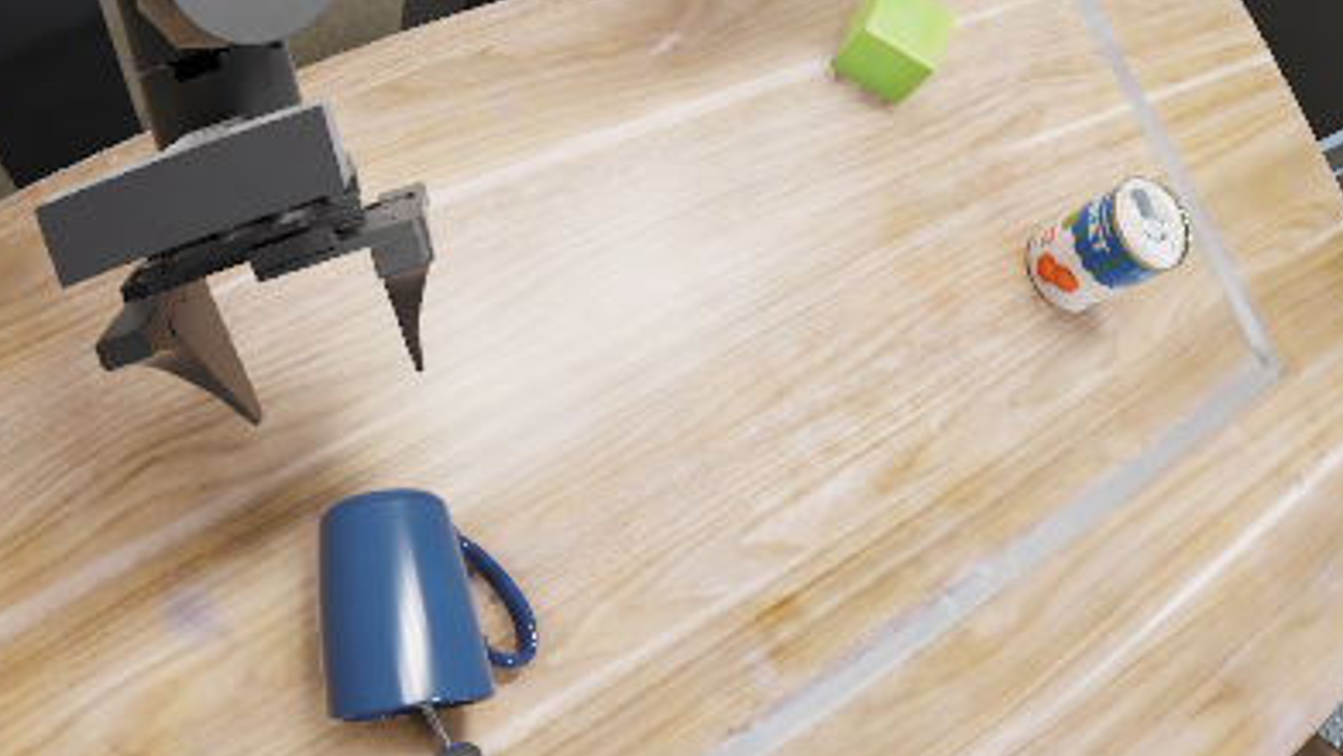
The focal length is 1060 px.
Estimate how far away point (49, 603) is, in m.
0.456
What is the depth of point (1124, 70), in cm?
80.5
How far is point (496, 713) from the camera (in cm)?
54.0
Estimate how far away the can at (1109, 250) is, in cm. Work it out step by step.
Real size ≈ 6.3 cm
Edge pixels: (1085, 202), (1128, 288)
Size in pixels = √((1128 - 1085)² + (288 - 202)²) = 96 px
Distance from the camera = focal length · real size / size in pixels = 1060 · 6.3 / 96 = 69.6 cm
